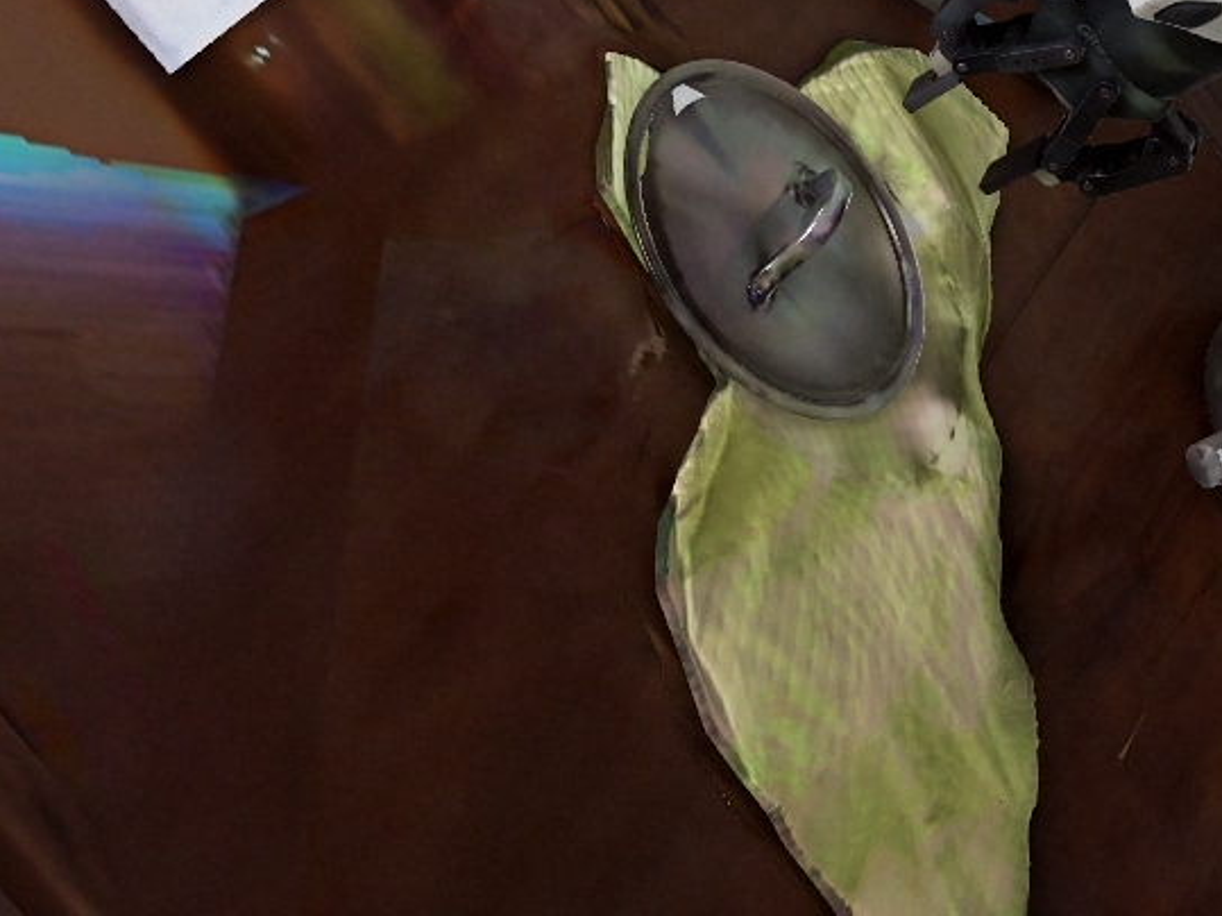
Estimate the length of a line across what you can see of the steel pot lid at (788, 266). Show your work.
True span ≈ 19.5 cm
Edge pixels: (671, 70), (876, 412)
Span in pixels = √((876 - 671)² + (412 - 70)²) = 399 px
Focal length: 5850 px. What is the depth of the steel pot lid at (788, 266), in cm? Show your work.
Depth = focal length · true span / span in pixels = 5850 · 19.5 / 399 = 285.9 cm
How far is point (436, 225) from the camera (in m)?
2.707
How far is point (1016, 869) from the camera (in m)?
2.807
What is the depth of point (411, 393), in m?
2.651
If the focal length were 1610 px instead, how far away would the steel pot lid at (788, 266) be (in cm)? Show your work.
Depth = focal length · true span / span in pixels = 1610 · 19.5 / 399 = 78.7 cm
